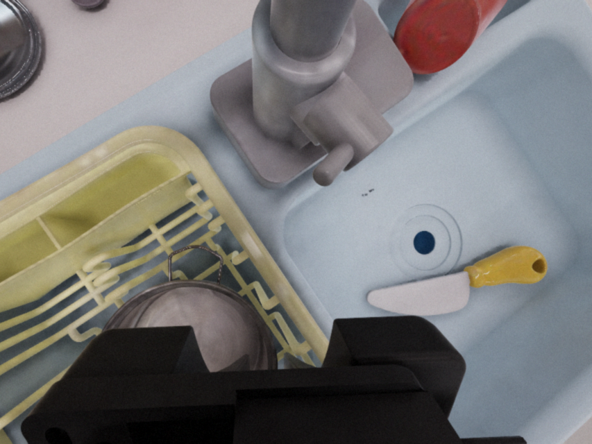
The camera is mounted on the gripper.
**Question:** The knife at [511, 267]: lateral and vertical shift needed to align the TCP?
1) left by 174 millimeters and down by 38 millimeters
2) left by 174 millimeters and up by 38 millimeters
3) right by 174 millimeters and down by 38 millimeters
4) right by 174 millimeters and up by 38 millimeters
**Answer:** 4

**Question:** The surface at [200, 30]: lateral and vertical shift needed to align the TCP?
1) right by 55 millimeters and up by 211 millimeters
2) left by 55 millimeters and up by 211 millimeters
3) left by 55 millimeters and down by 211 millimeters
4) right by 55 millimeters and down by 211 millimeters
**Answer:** 2

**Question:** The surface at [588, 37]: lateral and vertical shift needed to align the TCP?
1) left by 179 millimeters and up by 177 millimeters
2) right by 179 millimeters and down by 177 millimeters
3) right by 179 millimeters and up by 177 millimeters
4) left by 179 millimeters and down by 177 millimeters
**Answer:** 3

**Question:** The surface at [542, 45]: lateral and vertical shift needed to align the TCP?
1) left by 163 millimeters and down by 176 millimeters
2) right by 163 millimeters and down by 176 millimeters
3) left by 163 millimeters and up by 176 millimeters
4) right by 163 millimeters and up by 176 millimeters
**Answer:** 4

